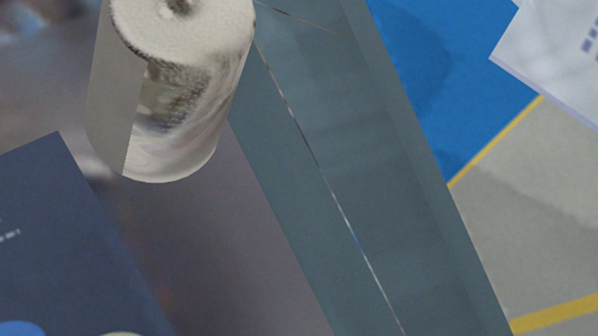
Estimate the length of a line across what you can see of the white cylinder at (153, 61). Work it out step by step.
Real size ≈ 4.9 cm
Opposite edges: (94, 50), (239, 79)
Apparent size = sqrt((239 - 94)^2 + (79 - 50)^2) = 148 px
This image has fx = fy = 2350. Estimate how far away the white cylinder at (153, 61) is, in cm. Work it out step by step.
Distance = focal length * real size / apparent size = 2350 * 4.9 / 148 = 77.8 cm
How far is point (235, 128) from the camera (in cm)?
83.9
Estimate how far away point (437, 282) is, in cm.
75.8
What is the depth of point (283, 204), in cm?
81.6
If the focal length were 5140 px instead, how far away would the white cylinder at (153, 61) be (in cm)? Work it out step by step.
Distance = focal length * real size / apparent size = 5140 * 4.9 / 148 = 170.2 cm
